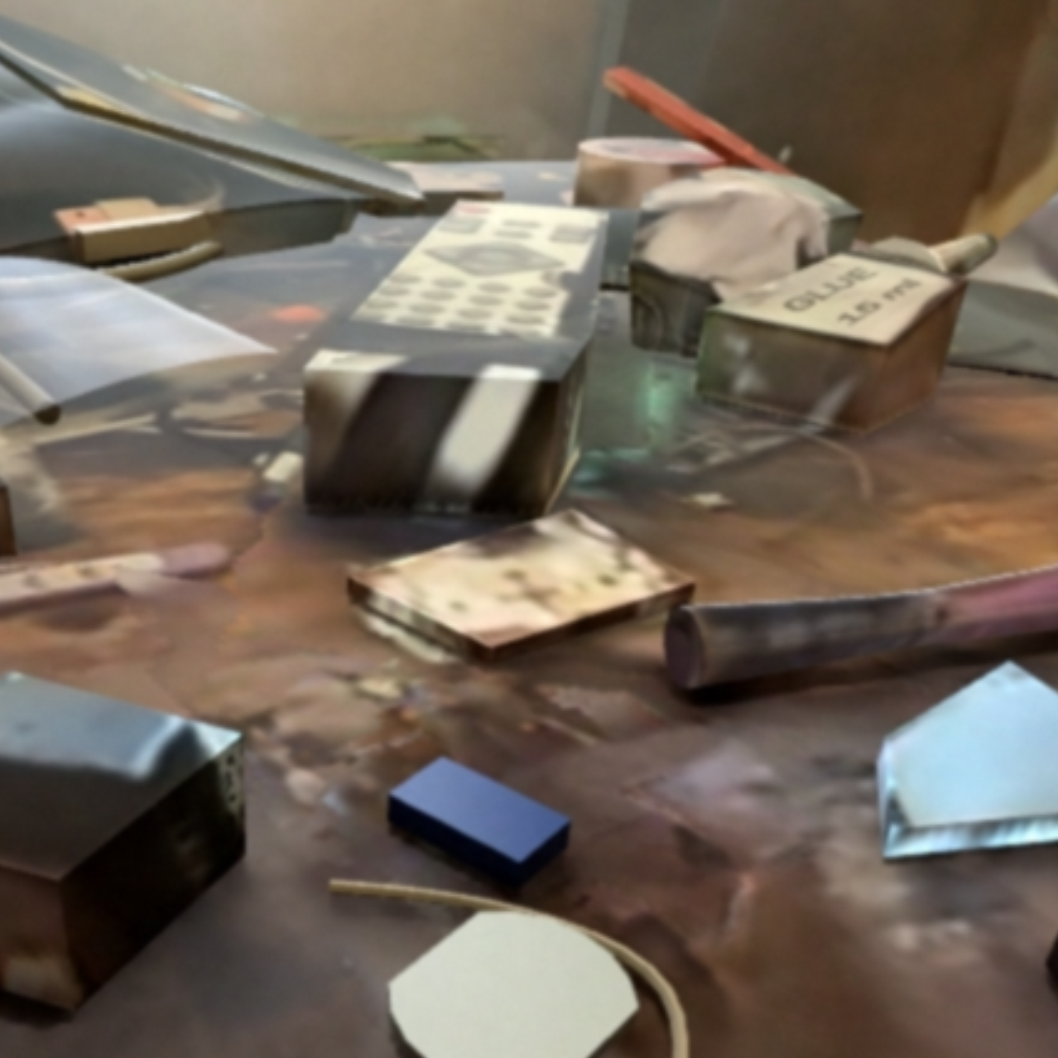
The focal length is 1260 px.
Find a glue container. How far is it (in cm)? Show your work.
Pixel: (895, 311)
Endpoints: (730, 298), (948, 350)
Size in pixels = sqrt((948 - 730)^2 + (350 - 298)^2) = 224 px
Real size: about 4.8 cm
Distance = focal length * real size / size in pixels = 1260 * 4.8 / 224 = 27.0 cm
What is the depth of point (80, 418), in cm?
25.3
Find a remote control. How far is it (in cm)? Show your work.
Pixel: (495, 356)
Endpoints: (324, 347), (588, 368)
Size in pixels = sqrt((588 - 324)^2 + (368 - 347)^2) = 265 px
Real size: about 4.7 cm
Distance = focal length * real size / size in pixels = 1260 * 4.7 / 265 = 22.3 cm
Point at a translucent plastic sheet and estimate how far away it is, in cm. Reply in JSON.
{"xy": [8, 326], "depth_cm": 25.9}
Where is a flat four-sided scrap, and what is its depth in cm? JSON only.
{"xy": [1026, 768], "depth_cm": 15.0}
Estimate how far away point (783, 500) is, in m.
0.229
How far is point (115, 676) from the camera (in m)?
0.170
